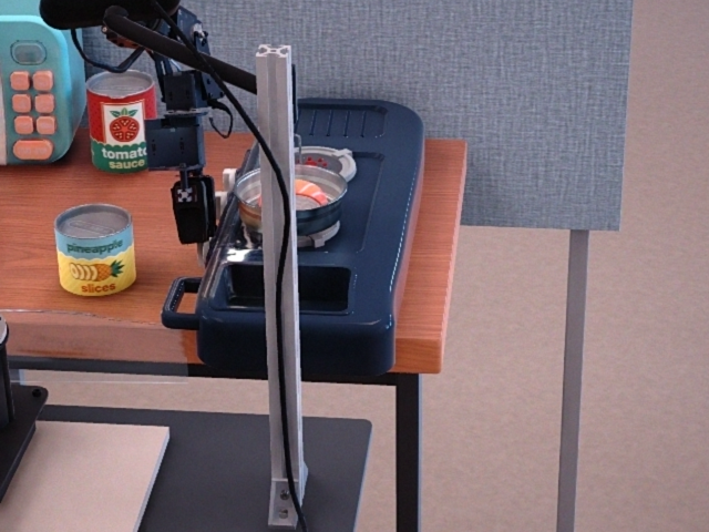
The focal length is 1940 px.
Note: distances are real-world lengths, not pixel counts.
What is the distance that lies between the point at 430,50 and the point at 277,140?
0.661 meters

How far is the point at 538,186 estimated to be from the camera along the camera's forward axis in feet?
6.364

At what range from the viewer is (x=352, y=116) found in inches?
73.42

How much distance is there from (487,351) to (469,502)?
40.0 cm

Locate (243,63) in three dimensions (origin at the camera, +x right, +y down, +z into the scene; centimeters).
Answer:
(-11.0, -19.9, 191.0)

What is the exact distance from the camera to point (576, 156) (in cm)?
192.0

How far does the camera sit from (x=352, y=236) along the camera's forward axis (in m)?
1.643

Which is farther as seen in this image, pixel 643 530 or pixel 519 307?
pixel 519 307

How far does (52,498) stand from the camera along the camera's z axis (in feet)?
4.502

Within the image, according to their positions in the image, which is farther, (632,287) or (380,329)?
(632,287)

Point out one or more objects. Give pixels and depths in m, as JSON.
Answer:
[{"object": "tomato sauce can", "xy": [129, 146], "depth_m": 1.840}]

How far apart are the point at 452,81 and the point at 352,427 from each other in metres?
0.534

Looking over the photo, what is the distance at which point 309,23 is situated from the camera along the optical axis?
188.3 centimetres

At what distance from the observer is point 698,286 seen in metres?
3.132

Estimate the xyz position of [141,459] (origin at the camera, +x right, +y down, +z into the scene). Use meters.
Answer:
(-0.156, 0.141, 1.414)

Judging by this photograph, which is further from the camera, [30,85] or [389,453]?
[389,453]

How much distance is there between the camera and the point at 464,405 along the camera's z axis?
282.5cm

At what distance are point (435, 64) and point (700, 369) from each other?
116.0 centimetres
